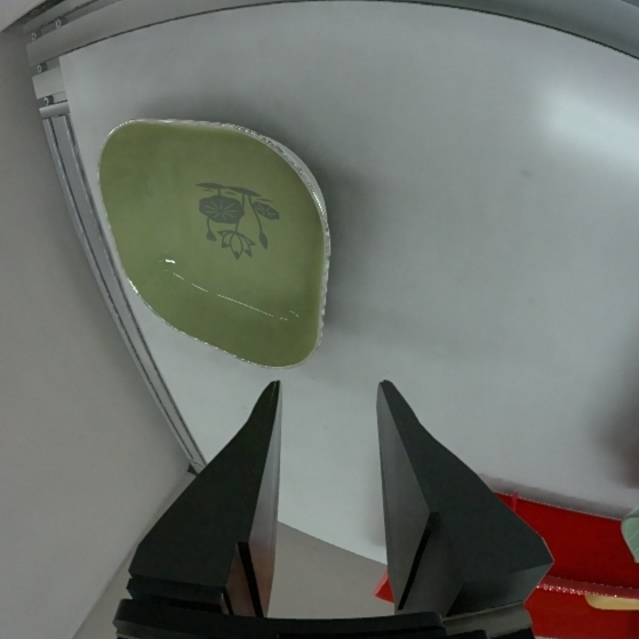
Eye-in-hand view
<question>Is it the green dish near (189, 222) or the surface at (64, 560) that's farther from the camera?
(A) the green dish near (189, 222) (B) the surface at (64, 560)</question>
<answer>B</answer>
<question>Is it the surface at (257, 550) or the surface at (436, 308) that's farther from the camera?
(A) the surface at (257, 550) (B) the surface at (436, 308)</question>
<answer>B</answer>
<question>Is it the surface at (113, 146) or the surface at (468, 124) that's farther from the camera?
(A) the surface at (113, 146) (B) the surface at (468, 124)</question>
<answer>A</answer>
<question>Is the surface at (57, 596) at less than 160 mm from the camera?
(A) Yes (B) No</question>
<answer>B</answer>
<question>Depth to the surface at (102, 480), please.
(A) 446 mm (B) 987 mm (C) 300 mm (D) 664 mm</question>
<answer>A</answer>
<question>Please determine how far apart the green dish near (189, 222) and the surface at (64, 560) are.
(A) 524 mm (B) 1060 mm</question>
<answer>A</answer>
